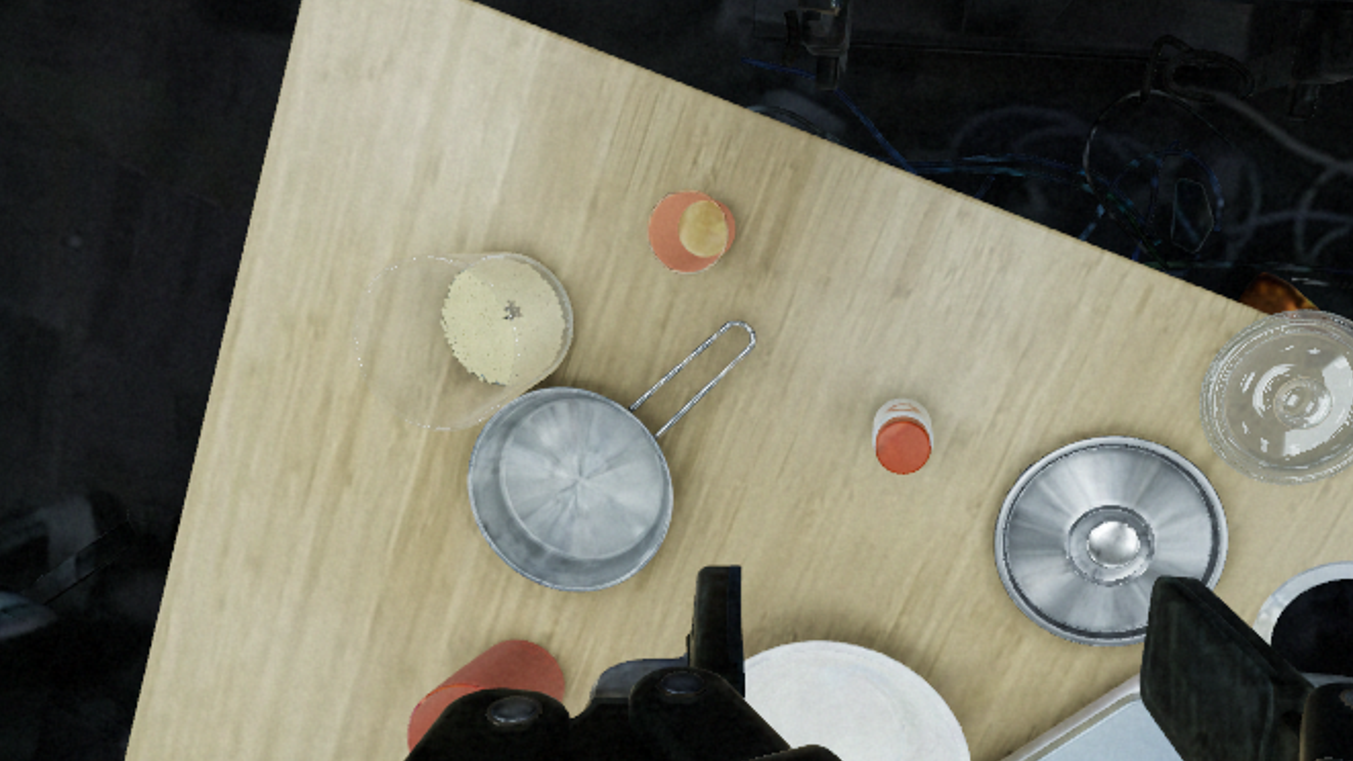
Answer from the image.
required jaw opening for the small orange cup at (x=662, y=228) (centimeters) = 4.3
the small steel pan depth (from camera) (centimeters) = 60.0
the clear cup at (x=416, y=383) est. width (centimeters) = 11.6
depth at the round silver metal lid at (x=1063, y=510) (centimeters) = 55.1
